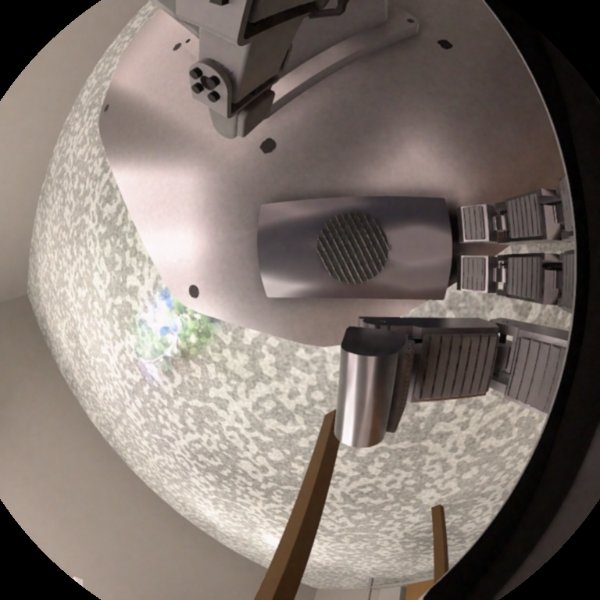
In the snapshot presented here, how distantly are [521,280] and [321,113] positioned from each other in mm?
174

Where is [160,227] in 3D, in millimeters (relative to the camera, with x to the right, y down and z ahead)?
(-139, -72, 213)

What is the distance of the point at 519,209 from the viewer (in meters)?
0.085

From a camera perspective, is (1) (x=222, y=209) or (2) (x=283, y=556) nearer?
(1) (x=222, y=209)

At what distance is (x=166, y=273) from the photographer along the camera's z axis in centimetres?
22.4

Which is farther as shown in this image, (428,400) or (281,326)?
(281,326)

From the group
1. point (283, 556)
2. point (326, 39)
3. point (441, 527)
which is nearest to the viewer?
point (326, 39)

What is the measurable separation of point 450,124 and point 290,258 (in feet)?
0.527

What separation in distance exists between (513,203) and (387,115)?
0.109 m

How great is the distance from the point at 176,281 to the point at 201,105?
0.577ft

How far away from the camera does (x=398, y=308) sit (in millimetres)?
172

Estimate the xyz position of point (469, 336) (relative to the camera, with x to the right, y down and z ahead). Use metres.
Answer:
(0.051, 0.011, 0.062)

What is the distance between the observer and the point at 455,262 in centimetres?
15.3

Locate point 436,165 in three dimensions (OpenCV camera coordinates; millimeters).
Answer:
(97, -95, 139)

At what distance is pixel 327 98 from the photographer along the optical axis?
14.6cm

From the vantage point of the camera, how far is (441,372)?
6.4 cm

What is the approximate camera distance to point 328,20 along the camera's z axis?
9.1 cm

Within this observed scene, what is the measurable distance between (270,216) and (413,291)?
112mm

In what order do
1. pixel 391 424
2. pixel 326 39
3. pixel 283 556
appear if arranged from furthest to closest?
pixel 283 556
pixel 326 39
pixel 391 424

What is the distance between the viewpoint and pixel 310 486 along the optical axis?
429mm

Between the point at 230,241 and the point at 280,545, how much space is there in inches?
20.11

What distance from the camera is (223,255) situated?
0.658ft

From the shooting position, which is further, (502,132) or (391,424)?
(502,132)
